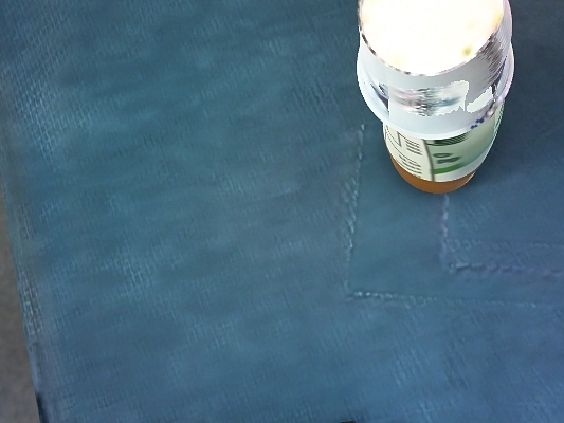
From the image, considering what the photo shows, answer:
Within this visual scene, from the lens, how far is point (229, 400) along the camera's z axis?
0.58 meters

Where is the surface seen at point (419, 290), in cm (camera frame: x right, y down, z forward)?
(7.5, 4.3, 57.7)

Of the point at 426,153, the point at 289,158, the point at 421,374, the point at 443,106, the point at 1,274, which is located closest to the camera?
the point at 443,106

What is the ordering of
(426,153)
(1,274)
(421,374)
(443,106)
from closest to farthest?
(443,106), (426,153), (421,374), (1,274)

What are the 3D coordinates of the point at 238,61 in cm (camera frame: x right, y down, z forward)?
(-2.6, -8.9, 62.5)

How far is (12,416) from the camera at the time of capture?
1384mm

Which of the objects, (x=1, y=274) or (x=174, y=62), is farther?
(x=1, y=274)

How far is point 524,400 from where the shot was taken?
1.819 feet

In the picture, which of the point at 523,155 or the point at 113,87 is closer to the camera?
the point at 523,155

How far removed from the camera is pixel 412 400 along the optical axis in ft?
1.84

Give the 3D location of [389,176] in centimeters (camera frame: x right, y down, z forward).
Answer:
(6.1, -2.0, 59.5)

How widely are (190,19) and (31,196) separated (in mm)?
143

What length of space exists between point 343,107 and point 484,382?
0.17 metres

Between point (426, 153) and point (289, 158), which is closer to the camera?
point (426, 153)

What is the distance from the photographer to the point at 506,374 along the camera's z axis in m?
0.56

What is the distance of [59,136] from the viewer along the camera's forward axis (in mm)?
629

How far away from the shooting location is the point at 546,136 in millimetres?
588

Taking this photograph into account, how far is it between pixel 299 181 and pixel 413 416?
146mm

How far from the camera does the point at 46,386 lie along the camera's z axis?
1.940 feet

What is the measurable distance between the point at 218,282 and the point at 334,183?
8.7 cm

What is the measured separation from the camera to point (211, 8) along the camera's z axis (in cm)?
63.6

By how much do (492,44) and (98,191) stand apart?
291mm

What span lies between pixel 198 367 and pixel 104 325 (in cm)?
6.0
